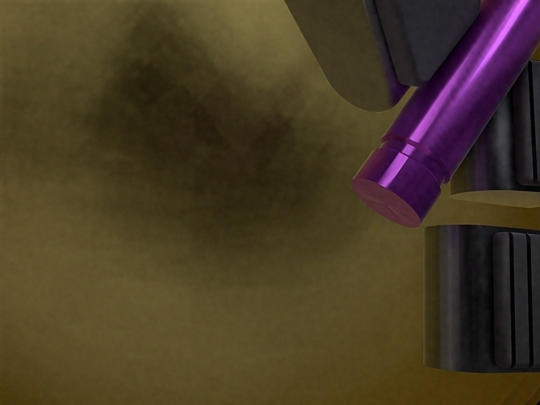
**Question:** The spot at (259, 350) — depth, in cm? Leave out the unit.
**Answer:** 17.1

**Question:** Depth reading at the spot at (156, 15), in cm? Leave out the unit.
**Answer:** 15.3

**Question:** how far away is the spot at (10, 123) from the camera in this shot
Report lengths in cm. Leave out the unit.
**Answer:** 14.6

